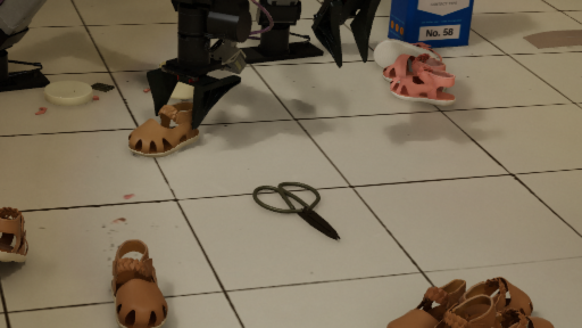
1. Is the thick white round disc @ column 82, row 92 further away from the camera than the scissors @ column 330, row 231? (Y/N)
Y
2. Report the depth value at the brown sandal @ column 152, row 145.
about 7.0 ft
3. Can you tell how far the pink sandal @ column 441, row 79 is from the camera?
about 8.0 ft
